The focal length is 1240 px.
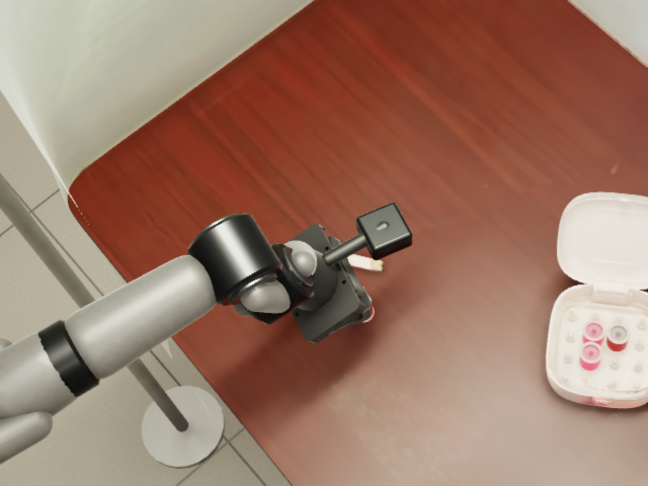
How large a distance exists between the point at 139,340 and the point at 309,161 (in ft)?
1.436

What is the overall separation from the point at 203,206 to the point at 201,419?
74.7cm

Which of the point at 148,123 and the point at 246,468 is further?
the point at 246,468

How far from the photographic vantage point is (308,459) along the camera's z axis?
1.250 metres

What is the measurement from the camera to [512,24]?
144.6cm

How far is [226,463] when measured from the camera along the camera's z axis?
2036 millimetres

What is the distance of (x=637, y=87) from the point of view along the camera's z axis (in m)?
1.386

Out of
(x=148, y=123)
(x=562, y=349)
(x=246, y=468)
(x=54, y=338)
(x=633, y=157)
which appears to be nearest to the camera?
(x=54, y=338)

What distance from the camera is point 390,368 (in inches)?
50.43

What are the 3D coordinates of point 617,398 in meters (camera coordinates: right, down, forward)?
(0.283, 0.150, 1.201)

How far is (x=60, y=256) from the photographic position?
58.39 inches

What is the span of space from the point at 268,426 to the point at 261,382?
0.162 feet

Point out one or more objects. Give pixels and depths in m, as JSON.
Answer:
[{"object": "red thread spool", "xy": [618, 338], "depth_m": 1.234}, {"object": "pink thread spool", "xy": [593, 333], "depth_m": 1.251}]

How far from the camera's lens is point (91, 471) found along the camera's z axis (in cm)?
206.2

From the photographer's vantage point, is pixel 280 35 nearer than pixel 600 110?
No

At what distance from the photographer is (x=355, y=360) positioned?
1.290m

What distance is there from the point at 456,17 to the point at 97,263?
1002 mm

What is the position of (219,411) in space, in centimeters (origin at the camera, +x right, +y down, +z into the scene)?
(-17.4, 28.0, 206.4)
